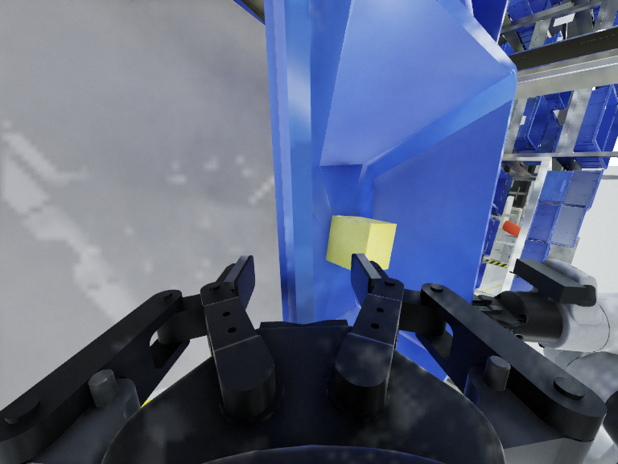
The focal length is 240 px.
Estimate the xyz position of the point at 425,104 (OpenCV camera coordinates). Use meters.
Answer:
(0.118, -0.130, 0.240)

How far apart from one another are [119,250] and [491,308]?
0.511 metres

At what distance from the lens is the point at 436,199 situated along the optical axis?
0.334 m

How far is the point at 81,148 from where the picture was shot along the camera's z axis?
23.3 cm

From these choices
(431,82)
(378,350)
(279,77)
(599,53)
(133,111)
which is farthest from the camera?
(599,53)

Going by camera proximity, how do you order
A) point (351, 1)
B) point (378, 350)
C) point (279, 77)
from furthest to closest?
point (351, 1) > point (279, 77) > point (378, 350)

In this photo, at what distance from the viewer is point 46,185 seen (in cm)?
22.3

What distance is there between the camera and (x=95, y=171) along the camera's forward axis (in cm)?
24.4

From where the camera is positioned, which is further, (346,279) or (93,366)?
(346,279)

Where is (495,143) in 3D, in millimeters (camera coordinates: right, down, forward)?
(237, -112, 300)

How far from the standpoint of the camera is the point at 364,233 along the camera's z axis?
263 mm

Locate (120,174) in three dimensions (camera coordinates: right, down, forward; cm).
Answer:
(-20.6, -6.3, 25.7)

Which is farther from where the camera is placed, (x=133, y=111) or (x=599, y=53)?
(x=599, y=53)

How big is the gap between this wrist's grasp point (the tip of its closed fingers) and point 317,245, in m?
0.143

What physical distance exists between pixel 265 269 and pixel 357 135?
27.1 centimetres

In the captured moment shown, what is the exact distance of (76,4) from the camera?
212 millimetres

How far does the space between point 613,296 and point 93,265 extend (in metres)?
0.685

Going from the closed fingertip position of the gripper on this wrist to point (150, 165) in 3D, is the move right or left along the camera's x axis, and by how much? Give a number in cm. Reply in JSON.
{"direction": "left", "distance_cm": 18.0}

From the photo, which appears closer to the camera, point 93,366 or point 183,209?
point 93,366

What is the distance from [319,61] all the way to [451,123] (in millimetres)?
242

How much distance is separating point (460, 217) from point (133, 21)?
44.7 cm

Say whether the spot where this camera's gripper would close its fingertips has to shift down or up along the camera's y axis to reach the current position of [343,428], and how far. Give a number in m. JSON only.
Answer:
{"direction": "down", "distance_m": 0.017}

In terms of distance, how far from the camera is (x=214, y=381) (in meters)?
0.060

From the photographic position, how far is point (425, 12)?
0.140 meters

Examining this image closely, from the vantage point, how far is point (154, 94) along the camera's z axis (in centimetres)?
26.1

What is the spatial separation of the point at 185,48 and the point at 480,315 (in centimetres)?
36.6

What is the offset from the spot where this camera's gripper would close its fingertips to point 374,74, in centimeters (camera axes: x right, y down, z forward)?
(5.1, -13.7, 1.9)
